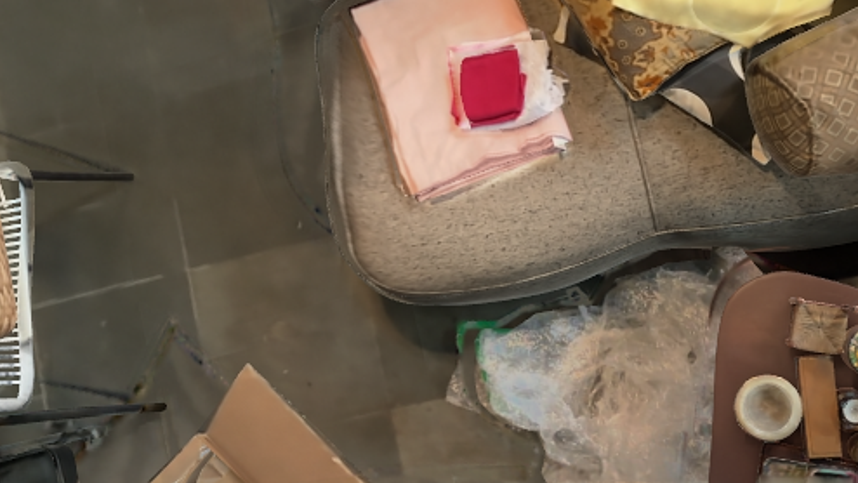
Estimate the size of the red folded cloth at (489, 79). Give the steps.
Actual size ≈ 12.8 cm
Endpoints: (486, 54), (496, 121)
Size in the image = √((496 − 486)² + (121 − 54)²) = 68 px
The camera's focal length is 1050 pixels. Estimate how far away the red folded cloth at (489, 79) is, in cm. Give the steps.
Distance from the camera = focal length × actual size ÷ size in the image = 1050 × 12.8 ÷ 68 = 197.6 cm
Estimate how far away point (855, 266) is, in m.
2.277
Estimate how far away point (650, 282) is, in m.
2.189
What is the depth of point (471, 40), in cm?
198.2
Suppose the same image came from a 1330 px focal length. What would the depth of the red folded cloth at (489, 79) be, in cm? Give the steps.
Distance from the camera = focal length × actual size ÷ size in the image = 1330 × 12.8 ÷ 68 = 250.4 cm
